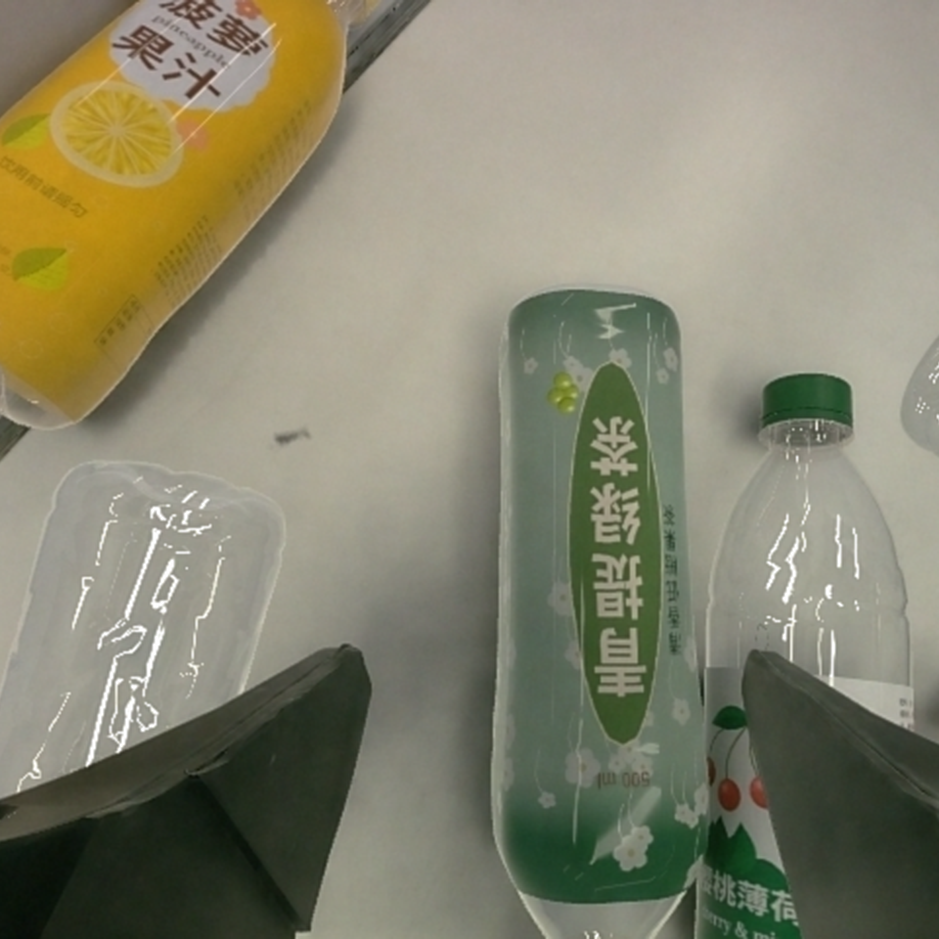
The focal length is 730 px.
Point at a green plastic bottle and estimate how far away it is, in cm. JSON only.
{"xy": [566, 771], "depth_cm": 19.4}
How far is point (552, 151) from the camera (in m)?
0.312
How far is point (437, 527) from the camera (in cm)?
26.3
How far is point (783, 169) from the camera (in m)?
0.330
